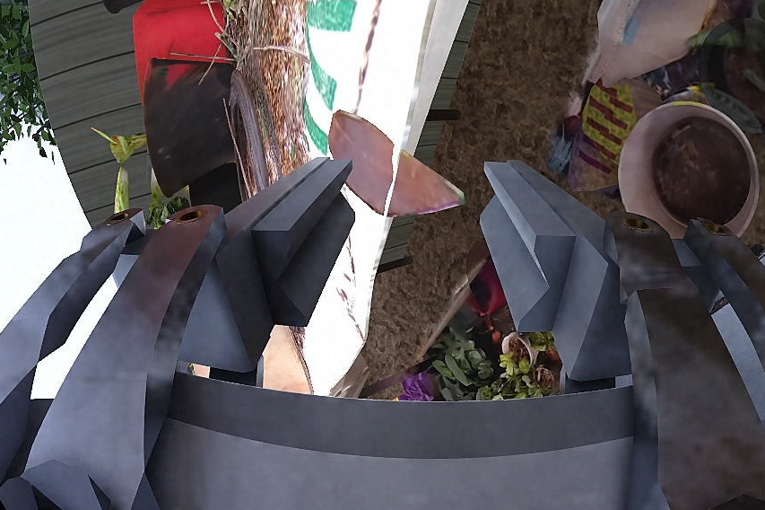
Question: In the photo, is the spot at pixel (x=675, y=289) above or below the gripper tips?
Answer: Below

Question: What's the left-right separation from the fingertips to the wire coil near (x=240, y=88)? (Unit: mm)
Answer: Left by 159 mm

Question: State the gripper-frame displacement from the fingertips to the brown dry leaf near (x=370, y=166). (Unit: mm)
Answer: Left by 19 mm, up by 2 mm, forward by 26 mm

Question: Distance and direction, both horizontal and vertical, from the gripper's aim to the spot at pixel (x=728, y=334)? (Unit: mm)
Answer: Right by 380 mm, down by 202 mm

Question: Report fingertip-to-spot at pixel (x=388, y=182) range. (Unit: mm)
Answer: 23 mm

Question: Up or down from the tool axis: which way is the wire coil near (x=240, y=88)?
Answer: Up

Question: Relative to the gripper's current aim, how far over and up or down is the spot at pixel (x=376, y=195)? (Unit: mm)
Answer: Left by 18 mm, down by 10 mm

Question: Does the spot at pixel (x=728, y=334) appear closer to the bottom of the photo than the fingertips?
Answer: Yes

